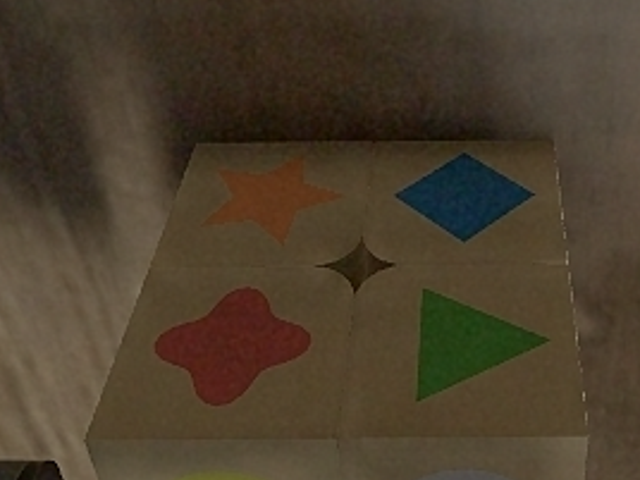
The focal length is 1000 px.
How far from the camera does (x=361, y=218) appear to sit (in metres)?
0.124

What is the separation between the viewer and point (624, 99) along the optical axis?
0.127 m

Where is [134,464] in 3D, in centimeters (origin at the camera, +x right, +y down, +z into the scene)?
(-1.8, 2.2, 10.6)

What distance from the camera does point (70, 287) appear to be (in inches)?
6.37

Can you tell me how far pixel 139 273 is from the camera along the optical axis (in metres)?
0.158

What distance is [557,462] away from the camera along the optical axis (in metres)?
0.099

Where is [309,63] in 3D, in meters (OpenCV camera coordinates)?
(-0.001, -0.023, 0.129)

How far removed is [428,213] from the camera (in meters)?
0.123

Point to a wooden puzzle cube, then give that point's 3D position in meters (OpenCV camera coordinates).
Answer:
(309, 316), at (-0.001, 0.008, 0.113)

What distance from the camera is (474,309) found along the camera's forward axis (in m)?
0.110

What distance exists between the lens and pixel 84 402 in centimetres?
18.0
